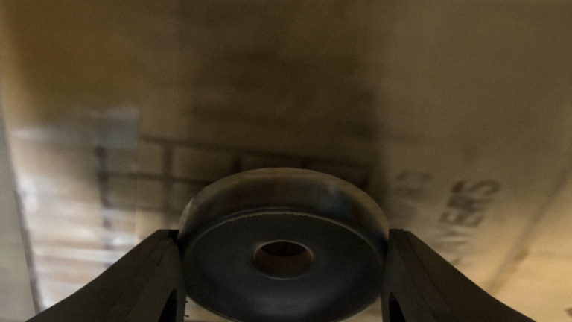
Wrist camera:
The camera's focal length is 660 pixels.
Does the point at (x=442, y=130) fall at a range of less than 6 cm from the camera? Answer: no
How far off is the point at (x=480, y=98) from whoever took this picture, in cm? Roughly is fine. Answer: 12 cm
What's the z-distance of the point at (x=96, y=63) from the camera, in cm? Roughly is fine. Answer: 11 cm
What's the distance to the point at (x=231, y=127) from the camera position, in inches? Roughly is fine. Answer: 5 in
